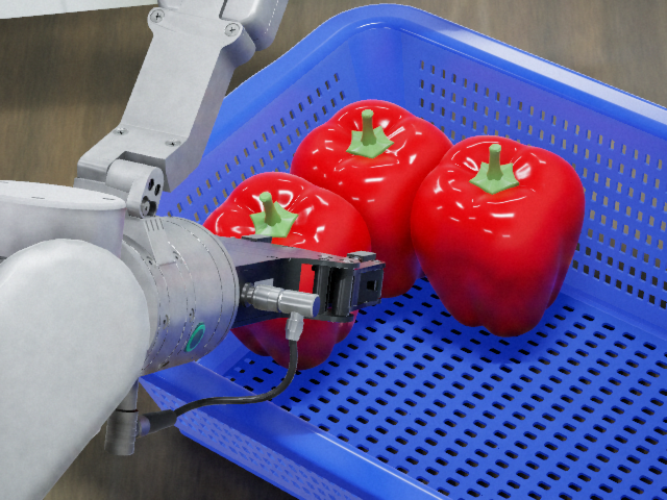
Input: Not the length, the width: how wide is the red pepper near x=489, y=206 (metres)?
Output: 0.083 metres
